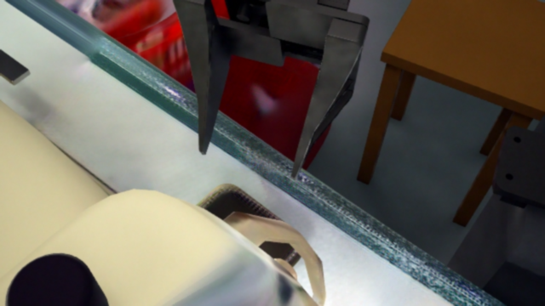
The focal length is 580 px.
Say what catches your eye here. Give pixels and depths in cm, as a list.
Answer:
- dark grey bar [11, 74]: 44.1 cm

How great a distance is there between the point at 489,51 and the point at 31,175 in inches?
36.06

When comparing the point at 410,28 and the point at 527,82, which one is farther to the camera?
the point at 410,28

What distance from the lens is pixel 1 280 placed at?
0.176m

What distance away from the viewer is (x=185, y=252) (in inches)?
7.20

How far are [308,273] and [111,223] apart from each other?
0.103m

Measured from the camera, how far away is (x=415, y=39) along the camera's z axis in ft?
3.321

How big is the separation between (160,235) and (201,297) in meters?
0.025

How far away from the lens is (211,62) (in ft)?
1.243

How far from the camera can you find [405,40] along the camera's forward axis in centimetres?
101.1

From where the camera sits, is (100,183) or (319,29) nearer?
(319,29)

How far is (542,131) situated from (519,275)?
0.128 metres

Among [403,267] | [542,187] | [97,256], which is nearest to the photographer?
[97,256]

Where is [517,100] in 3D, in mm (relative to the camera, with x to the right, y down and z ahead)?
(393, -84, 938)

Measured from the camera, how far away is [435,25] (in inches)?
40.65

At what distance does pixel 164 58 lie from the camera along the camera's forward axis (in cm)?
97.7

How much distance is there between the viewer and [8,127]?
24.9 centimetres

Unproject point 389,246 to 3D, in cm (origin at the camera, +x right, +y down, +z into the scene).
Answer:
(9.0, 7.1, 44.6)
